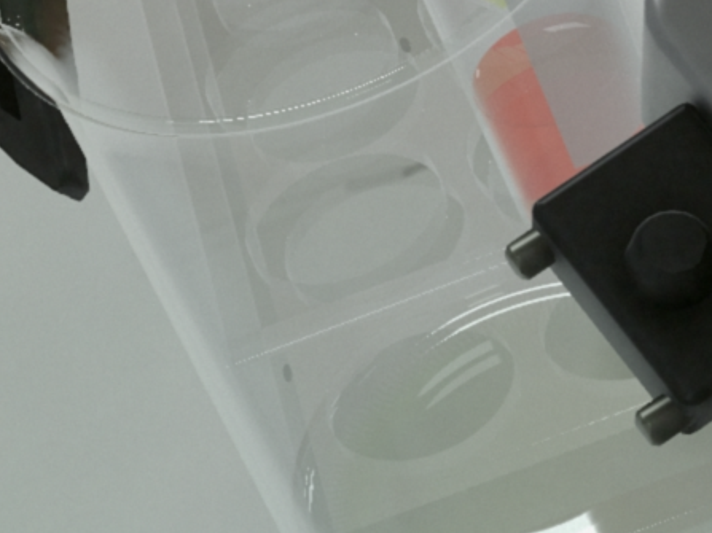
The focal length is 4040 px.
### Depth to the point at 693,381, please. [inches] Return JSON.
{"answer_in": 12.5}

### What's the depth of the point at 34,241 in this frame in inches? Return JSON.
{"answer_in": 28.7}

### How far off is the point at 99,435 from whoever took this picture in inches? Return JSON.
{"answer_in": 27.1}

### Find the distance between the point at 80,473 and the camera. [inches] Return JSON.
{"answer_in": 26.9}

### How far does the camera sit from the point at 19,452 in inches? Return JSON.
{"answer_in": 27.2}

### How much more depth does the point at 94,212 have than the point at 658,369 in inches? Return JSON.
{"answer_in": 16.2}

